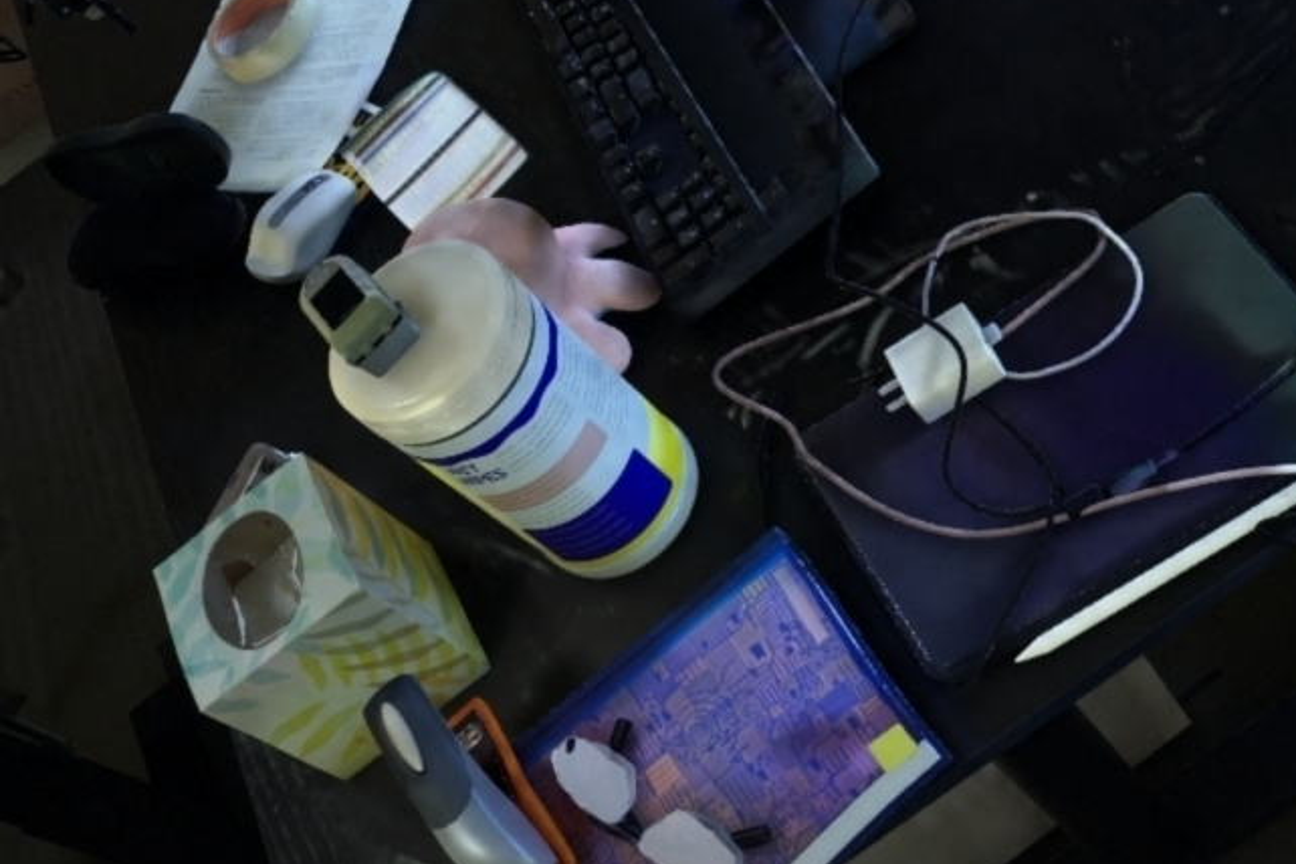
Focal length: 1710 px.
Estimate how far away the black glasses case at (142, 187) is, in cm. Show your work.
Physical size ≈ 11.7 cm
Opposite edges: (128, 123), (164, 278)
Apparent size = √((164 - 128)² + (278 - 123)²) = 159 px
Depth = focal length × physical size / apparent size = 1710 × 11.7 / 159 = 125.8 cm
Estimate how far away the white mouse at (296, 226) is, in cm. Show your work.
Physical size ≈ 9.8 cm
Opposite edges: (266, 282), (329, 169)
Apparent size = √((329 - 266)² + (282 - 169)²) = 129 px
Depth = focal length × physical size / apparent size = 1710 × 9.8 / 129 = 129.9 cm
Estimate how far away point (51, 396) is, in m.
2.544
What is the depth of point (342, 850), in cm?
100.8
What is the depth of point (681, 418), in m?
1.044
